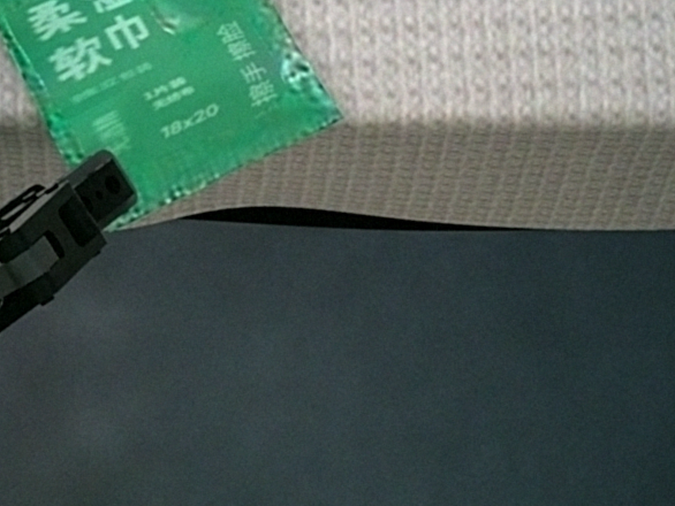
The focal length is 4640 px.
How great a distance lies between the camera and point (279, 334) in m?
2.35

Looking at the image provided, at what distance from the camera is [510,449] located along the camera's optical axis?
2.35m

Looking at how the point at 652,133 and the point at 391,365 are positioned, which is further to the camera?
the point at 391,365

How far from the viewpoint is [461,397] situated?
235.2 cm

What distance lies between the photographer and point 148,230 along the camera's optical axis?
2352mm

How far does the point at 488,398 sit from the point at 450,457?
36mm

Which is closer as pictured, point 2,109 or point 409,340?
point 2,109

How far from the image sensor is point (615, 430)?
2.36 m

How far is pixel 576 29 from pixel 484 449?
0.72m

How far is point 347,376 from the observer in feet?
7.71

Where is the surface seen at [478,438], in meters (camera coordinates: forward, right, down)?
(2.350, 0.071, 0.094)

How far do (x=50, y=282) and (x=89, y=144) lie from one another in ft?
0.52

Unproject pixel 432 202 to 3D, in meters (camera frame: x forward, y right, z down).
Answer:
(1.748, 0.036, -0.019)

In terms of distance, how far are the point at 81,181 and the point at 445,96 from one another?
0.16 meters

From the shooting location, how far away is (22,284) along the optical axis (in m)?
1.47

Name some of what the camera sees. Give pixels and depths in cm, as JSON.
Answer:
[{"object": "green packet", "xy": [150, 63], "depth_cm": 162.5}]

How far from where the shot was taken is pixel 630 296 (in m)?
2.37
